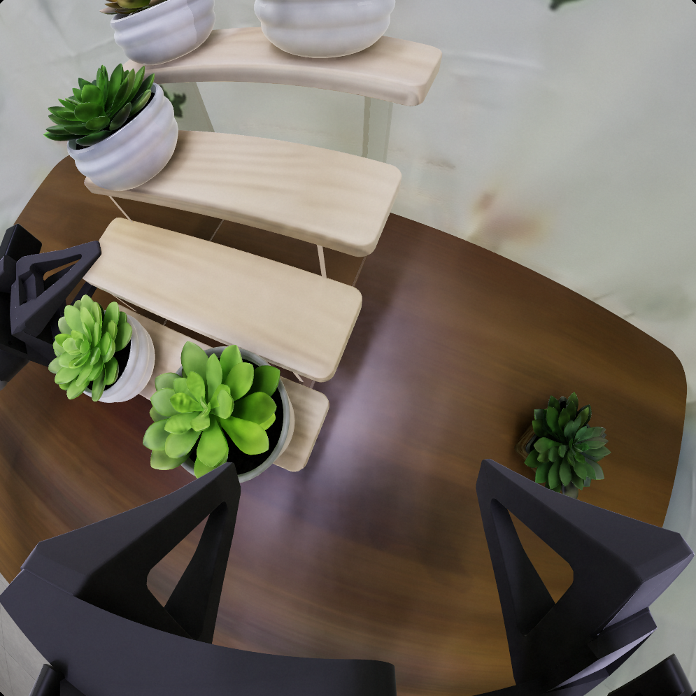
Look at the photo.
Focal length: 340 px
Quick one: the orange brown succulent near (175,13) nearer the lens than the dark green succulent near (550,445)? yep
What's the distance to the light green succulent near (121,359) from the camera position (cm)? approx. 18.1 cm
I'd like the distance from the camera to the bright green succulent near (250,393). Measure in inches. approx. 6.1 in
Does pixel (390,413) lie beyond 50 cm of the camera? nope
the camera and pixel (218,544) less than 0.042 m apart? nope
